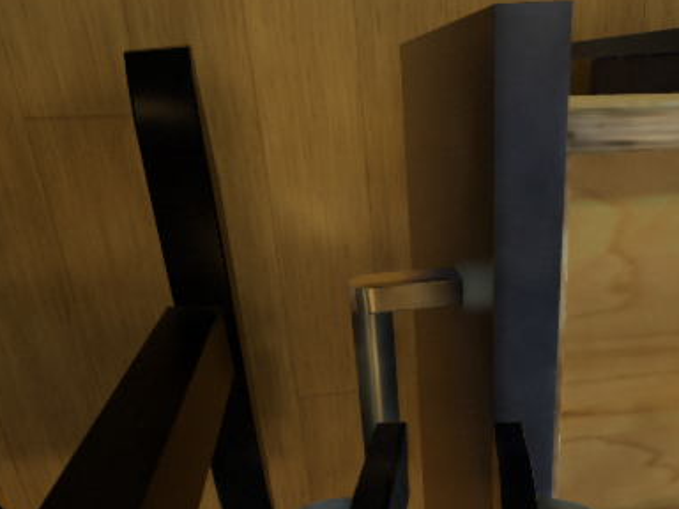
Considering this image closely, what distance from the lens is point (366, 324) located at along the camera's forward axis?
17.7cm

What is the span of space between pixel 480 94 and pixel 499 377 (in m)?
0.070

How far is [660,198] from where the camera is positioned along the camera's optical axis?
25.4 centimetres

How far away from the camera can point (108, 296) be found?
900 millimetres

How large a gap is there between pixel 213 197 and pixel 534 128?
0.592 m

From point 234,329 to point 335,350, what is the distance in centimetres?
23.4

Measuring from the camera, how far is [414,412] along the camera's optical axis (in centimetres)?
96.4

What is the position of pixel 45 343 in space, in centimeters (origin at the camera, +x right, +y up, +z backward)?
(-39.2, -13.0, -91.8)

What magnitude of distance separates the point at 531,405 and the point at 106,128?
79.0cm

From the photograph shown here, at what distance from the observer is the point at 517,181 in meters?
0.131

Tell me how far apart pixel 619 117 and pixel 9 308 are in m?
0.911

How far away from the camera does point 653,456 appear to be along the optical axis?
294mm

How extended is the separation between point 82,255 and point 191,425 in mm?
441

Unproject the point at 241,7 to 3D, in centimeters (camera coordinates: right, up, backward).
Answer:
(-11.0, 30.1, -79.9)

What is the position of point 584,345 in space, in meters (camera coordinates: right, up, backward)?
(0.123, -0.046, -0.274)

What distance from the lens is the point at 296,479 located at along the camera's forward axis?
99.3 cm

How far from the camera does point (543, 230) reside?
0.134 m

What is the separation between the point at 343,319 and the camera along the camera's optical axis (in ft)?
3.003
